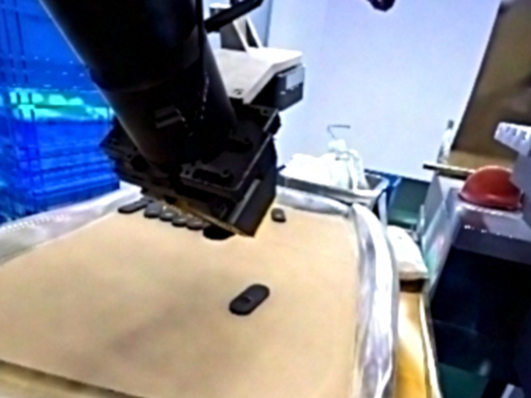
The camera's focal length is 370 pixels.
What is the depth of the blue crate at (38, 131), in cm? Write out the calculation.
Real size ~ 28.3 cm
Edge pixels: (26, 174), (34, 89)
Size in the image = sqrt((34 - 26)**2 + (174 - 89)**2) = 85 px
Distance from the camera = focal length * real size / size in the image = 370 * 28.3 / 85 = 123.2 cm
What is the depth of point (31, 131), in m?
1.26
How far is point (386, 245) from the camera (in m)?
0.42
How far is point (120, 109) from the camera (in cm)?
16.7
